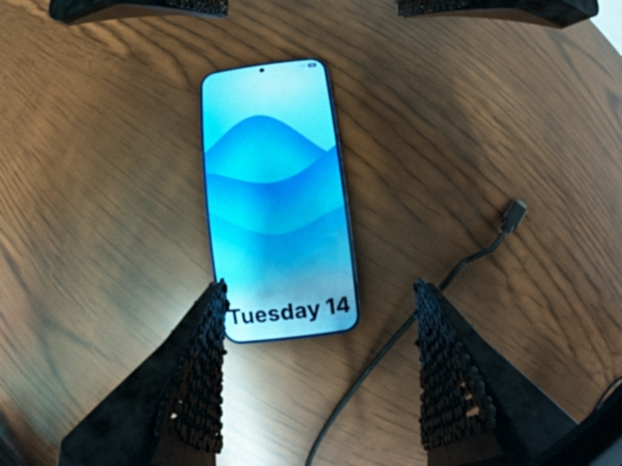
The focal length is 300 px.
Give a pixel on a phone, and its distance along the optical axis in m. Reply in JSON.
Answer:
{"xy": [274, 221], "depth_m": 0.155}

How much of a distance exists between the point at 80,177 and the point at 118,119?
47mm

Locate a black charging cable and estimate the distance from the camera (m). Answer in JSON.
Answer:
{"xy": [352, 392], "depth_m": 0.154}

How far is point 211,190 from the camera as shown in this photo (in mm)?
154

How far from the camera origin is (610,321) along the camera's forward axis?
16.7cm

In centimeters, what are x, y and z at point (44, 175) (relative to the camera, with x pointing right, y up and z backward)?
(-19.9, 4.3, -16.0)

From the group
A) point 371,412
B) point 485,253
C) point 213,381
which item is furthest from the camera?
point 371,412

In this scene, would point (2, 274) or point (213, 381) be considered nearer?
point (213, 381)

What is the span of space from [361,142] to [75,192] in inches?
7.55

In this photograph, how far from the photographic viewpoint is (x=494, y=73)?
0.17m

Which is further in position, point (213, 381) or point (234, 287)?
point (234, 287)

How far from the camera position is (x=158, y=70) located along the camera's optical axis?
0.539ft

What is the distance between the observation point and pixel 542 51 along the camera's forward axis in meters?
0.17

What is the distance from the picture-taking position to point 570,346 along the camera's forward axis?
0.543 feet

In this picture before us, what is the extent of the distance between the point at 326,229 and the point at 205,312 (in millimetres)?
83

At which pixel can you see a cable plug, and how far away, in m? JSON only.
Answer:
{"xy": [516, 212], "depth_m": 0.154}

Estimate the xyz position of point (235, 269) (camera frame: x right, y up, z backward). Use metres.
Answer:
(-0.040, -0.019, -0.154)

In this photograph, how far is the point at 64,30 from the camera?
164mm

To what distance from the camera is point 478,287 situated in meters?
0.17

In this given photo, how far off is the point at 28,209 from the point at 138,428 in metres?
0.22
